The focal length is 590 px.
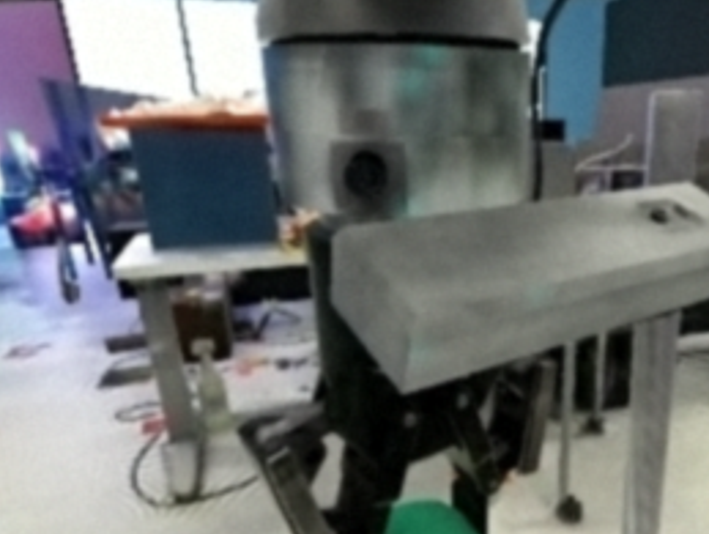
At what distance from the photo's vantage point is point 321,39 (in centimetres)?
18.4

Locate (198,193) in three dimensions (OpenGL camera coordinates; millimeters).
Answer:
(-305, 132, -1452)

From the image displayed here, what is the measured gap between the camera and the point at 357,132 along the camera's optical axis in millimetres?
181

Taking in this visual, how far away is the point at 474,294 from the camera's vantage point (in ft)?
0.407

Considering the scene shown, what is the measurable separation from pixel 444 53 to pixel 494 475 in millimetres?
181

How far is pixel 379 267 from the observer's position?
0.129 meters

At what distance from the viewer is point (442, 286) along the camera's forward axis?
4.93 inches

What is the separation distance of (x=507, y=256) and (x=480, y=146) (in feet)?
0.178

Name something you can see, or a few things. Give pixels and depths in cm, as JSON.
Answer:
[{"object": "blue box", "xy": [192, 198], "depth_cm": 145.2}]

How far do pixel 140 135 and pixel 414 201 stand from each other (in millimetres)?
1330

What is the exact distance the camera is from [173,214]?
1.452 meters

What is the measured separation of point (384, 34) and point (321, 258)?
71mm

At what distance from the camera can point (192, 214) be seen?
4.781ft

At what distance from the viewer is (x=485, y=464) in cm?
25.4

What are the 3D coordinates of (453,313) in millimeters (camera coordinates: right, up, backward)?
(22, -11, -120)
